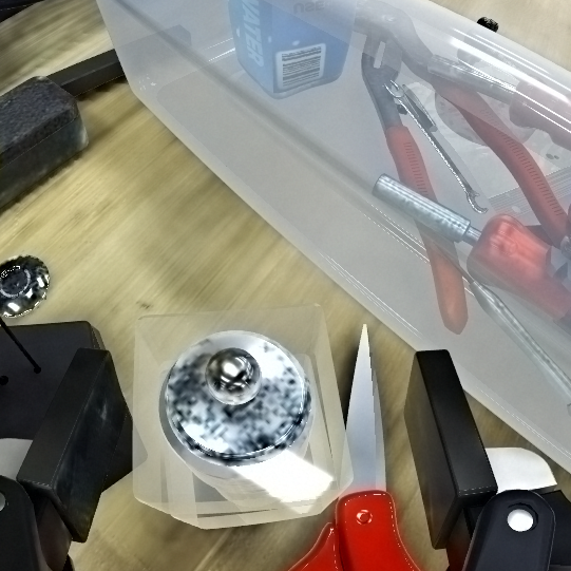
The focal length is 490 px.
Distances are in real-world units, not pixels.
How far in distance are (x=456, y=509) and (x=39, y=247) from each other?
0.640ft

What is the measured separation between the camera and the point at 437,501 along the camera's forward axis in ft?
0.268

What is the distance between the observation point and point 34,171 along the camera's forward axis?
0.214 meters

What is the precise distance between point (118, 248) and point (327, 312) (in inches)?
3.63

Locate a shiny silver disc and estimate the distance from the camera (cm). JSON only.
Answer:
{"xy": [7, 290], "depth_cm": 18.6}

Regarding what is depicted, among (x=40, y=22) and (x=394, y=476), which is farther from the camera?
(x=40, y=22)

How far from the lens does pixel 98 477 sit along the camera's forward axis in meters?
0.092

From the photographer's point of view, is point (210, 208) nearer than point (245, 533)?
No

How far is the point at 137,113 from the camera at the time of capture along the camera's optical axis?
9.87 inches

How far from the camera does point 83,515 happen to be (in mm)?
83

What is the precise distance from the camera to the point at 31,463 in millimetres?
74

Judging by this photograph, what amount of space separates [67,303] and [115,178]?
0.230 ft

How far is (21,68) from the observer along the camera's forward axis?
0.277 meters

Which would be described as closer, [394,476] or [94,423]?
[94,423]

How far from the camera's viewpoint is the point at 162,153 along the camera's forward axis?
0.768ft

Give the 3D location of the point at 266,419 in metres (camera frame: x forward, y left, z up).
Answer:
(0.086, 0.003, -0.024)

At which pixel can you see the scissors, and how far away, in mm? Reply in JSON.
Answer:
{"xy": [370, 536], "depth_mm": 137}

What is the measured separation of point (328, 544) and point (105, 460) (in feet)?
0.249

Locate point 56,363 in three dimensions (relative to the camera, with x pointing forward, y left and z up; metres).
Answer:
(0.158, 0.078, -0.030)
